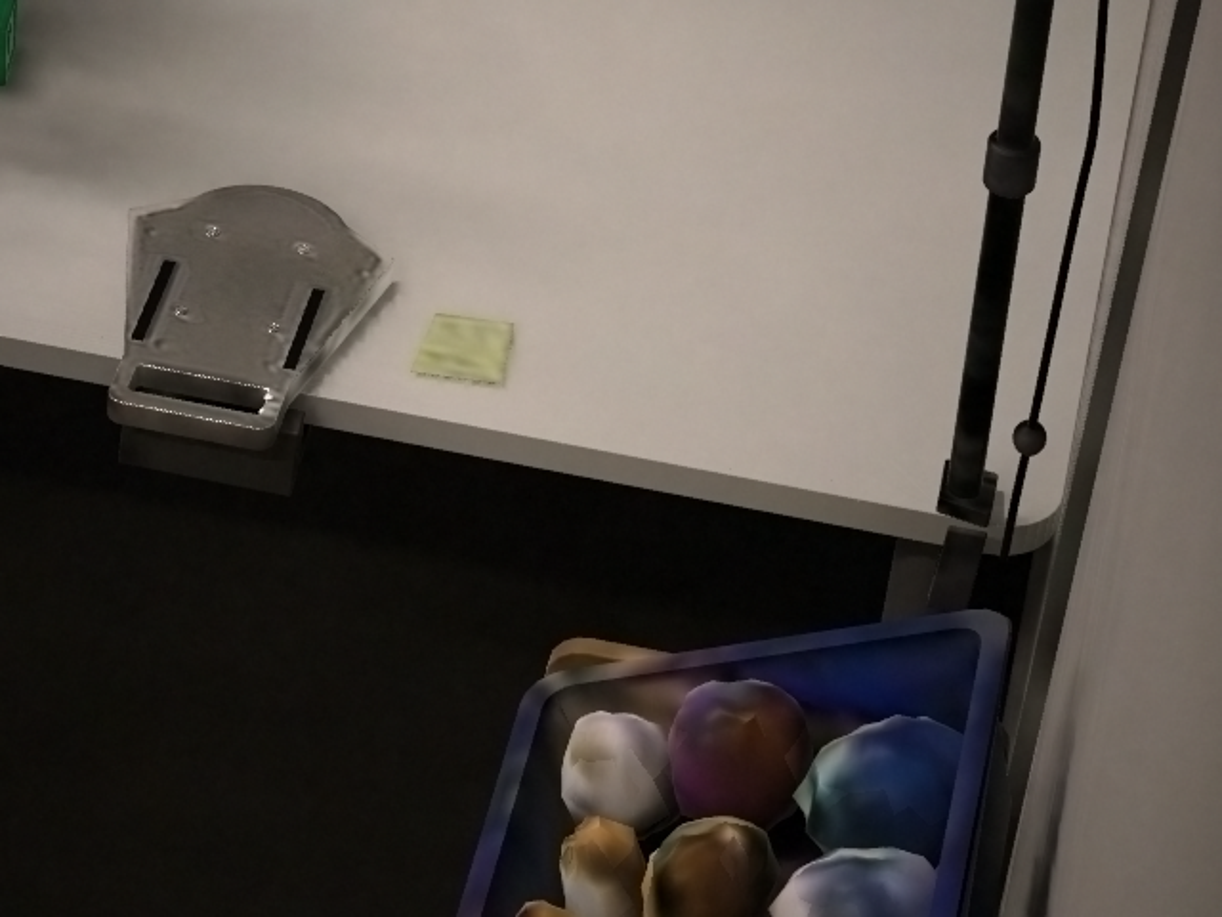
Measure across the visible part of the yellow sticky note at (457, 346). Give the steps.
Real size ≈ 6.1 cm
Endpoints: (424, 342), (507, 353)
Size in pixels = √((507 − 424)² + (353 − 342)²) = 84 px
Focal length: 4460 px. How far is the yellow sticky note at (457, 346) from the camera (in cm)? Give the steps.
Depth = focal length × real size / size in pixels = 4460 × 6.1 / 84 = 323.9 cm
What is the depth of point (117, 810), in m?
3.78
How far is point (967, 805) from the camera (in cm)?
259.8
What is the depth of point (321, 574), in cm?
403.2
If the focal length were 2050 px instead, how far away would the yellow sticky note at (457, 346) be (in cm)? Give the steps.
Depth = focal length × real size / size in pixels = 2050 × 6.1 / 84 = 148.9 cm
